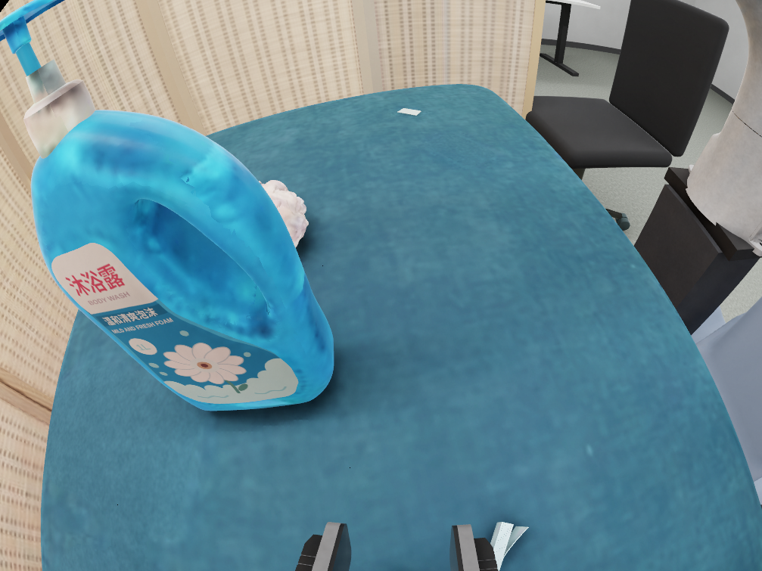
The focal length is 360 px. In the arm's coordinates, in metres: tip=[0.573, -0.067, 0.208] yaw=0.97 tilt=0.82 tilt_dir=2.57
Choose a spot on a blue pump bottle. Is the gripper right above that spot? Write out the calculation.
Blue pump bottle: at (140, 274)
Going straight down, the gripper lands at: (414, 539)
Error right in the picture ≈ -0.114 m
Error up in the picture ≈ 0.095 m
Picture right, in the arm's axes = (cos(yaw), sin(yaw)) = (cos(0.97), sin(0.97)) = (0.565, 0.825)
Picture up, in the arm's axes = (-sin(yaw), cos(yaw)) = (-0.825, 0.565)
Move = error right × picture right + error up × picture up = -0.114 × (0.565, 0.825) + 0.095 × (-0.825, 0.565) = (-0.143, -0.040) m
New position = tip + move = (0.573, -0.067) + (-0.143, -0.040) = (0.430, -0.107) m
Length of the move = √((-0.143)² + (-0.040)²) = 0.148 m
Lined up (within 0.02 m)? 0.148 ≥ 0.02, so no
